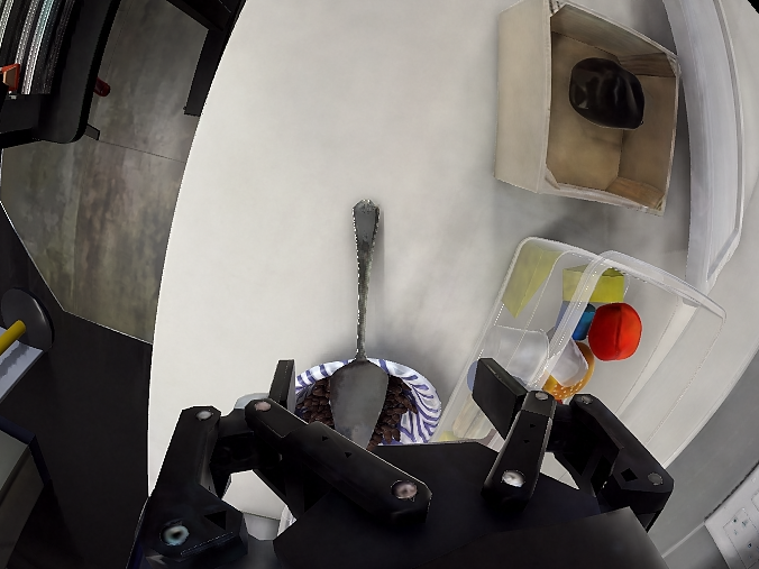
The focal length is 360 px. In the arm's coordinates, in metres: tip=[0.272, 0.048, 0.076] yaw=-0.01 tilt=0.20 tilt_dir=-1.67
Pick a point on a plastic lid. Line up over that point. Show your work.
Plastic lid: at (705, 250)
Spot straight below the gripper: (364, 281)
Offset right in the image ≈ 0.288 m
Offset up in the image ≈ 0.075 m
Image right, in the arm's axes = (cos(yaw), sin(yaw)) = (cos(-0.01), sin(-0.01)) = (1.000, -0.010)
Image up, in the arm's axes = (-sin(yaw), cos(yaw)) = (0.010, 1.000)
Move = offset right × image right + offset up × image up = 0.288 × (1.000, -0.010) + 0.075 × (0.010, 1.000) = (0.289, 0.072) m
Goal = tip + move = (0.272, 0.048) + (0.289, 0.072) = (0.561, 0.120) m
Length of the move = √(0.289² + 0.072²) = 0.298 m
Already lined up (within 0.02 m)? 0.298 ≥ 0.02, so no
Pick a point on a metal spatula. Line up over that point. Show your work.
Metal spatula: at (353, 385)
Spot straight below the gripper: (364, 281)
Offset right in the image ≈ -0.005 m
Offset up in the image ≈ -0.079 m
Image right, in the arm's axes = (cos(yaw), sin(yaw)) = (cos(-0.01), sin(-0.01)) = (1.000, -0.010)
Image up, in the arm's axes = (-sin(yaw), cos(yaw)) = (0.010, 1.000)
Move = offset right × image right + offset up × image up = -0.005 × (1.000, -0.010) + (-0.079) × (0.010, 1.000) = (-0.006, -0.079) m
Goal = tip + move = (0.272, 0.048) + (-0.006, -0.079) = (0.266, -0.031) m
Length of the move = √((-0.006)² + (-0.079)²) = 0.079 m
Already lined up (within 0.02 m)? 0.079 ≥ 0.02, so no
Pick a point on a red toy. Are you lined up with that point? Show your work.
Red toy: at (615, 333)
Spot straight below the gripper: (364, 281)
Offset right in the image ≈ 0.234 m
Offset up in the image ≈ -0.027 m
Image right, in the arm's axes = (cos(yaw), sin(yaw)) = (cos(-0.01), sin(-0.01)) = (1.000, -0.010)
Image up, in the arm's axes = (-sin(yaw), cos(yaw)) = (0.010, 1.000)
Move = offset right × image right + offset up × image up = 0.234 × (1.000, -0.010) + (-0.027) × (0.010, 1.000) = (0.234, -0.029) m
Goal = tip + move = (0.272, 0.048) + (0.234, -0.029) = (0.506, 0.019) m
Length of the move = √(0.234² + (-0.029)²) = 0.236 m
Lined up (within 0.02 m)? 0.236 ≥ 0.02, so no
